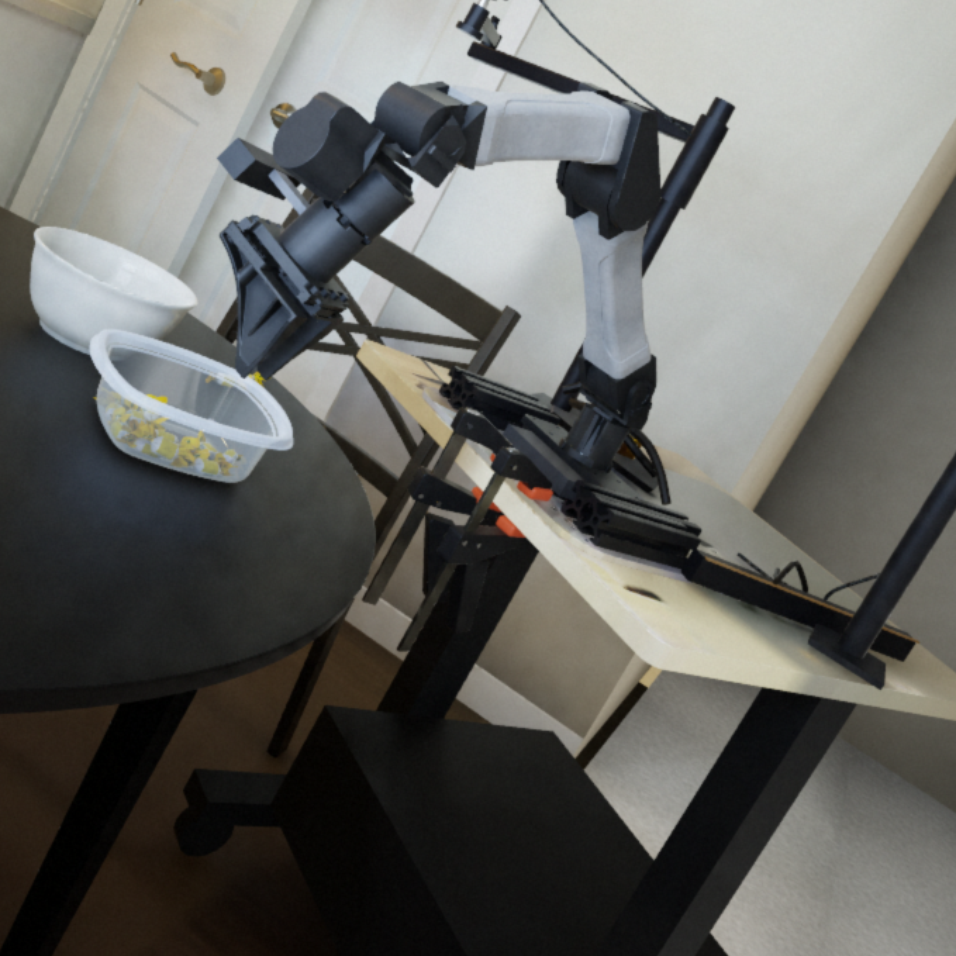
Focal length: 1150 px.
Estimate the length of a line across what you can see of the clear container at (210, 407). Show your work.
Real size ≈ 16.5 cm
Edge pixels: (100, 383), (291, 446)
Size in the image = √((291 - 100)² + (446 - 383)²) = 201 px
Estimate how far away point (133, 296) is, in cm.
106.8
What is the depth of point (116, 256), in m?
1.196
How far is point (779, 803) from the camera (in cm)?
129.8
